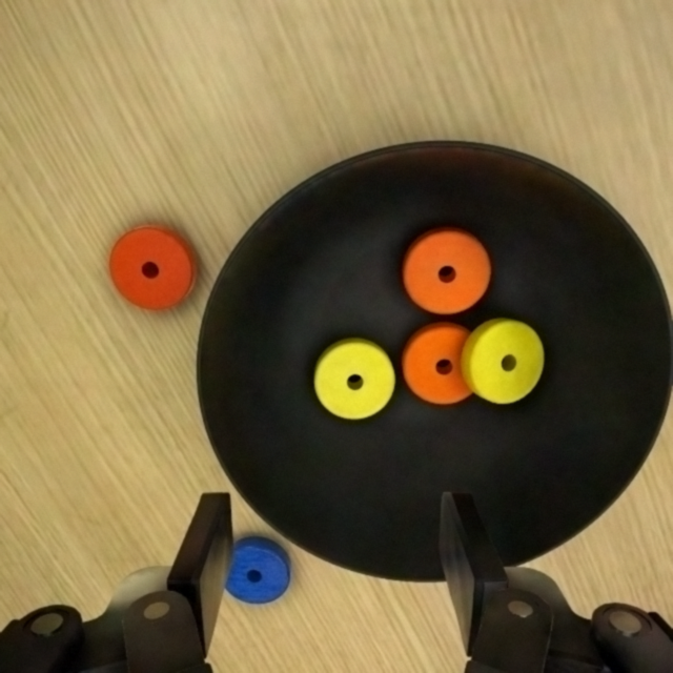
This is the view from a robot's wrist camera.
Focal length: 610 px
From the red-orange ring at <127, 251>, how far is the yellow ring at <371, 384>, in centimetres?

The distance separating the red-orange ring at <127, 251> and the yellow ring at <371, 384> is roughly 12.3 cm.

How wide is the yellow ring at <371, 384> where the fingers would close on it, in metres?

Side to side, the width of the yellow ring at <371, 384> is about 0.036 m.

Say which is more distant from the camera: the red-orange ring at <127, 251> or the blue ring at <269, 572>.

Between the red-orange ring at <127, 251> and the blue ring at <269, 572>, the object deeper in the scene is the blue ring.

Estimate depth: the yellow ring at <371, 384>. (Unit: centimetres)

From the lens, the yellow ring at <371, 384> is about 27.8 cm away.

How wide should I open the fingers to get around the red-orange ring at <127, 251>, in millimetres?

To grasp the red-orange ring at <127, 251>, the gripper must open about 37 mm.

